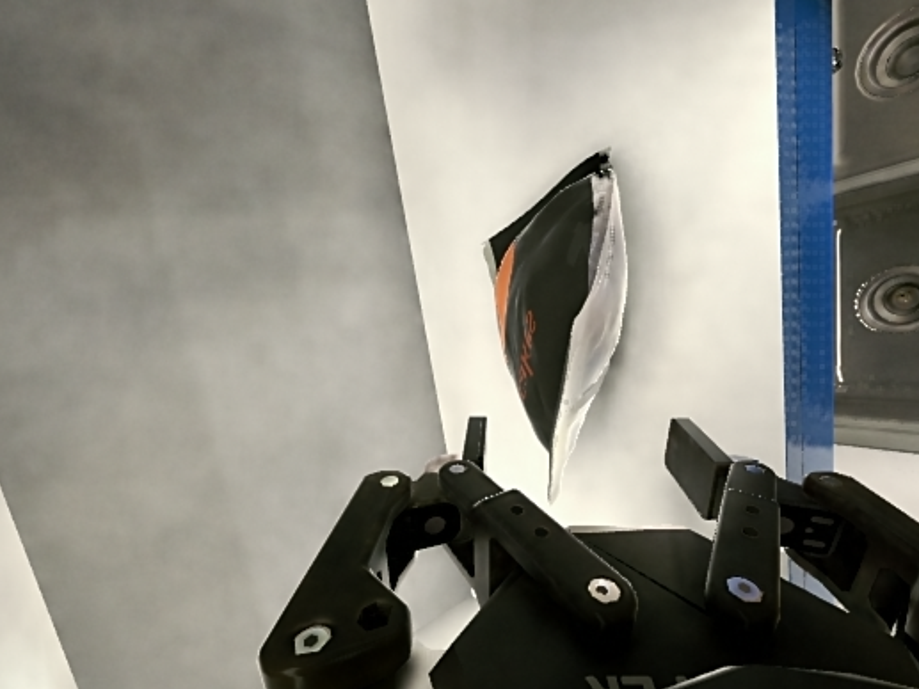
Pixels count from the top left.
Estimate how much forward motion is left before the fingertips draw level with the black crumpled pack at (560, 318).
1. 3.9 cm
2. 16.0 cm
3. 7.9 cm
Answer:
1
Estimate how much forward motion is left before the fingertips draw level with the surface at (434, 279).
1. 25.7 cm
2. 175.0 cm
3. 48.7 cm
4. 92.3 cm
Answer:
1
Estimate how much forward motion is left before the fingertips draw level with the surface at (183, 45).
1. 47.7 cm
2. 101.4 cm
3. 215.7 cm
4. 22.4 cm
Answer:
4
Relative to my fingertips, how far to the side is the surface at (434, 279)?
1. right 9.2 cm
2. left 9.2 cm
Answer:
2
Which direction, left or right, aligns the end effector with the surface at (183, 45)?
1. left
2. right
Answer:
1
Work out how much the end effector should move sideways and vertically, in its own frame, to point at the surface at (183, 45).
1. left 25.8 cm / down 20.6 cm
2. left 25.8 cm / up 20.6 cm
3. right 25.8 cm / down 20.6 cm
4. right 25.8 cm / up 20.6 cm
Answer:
2
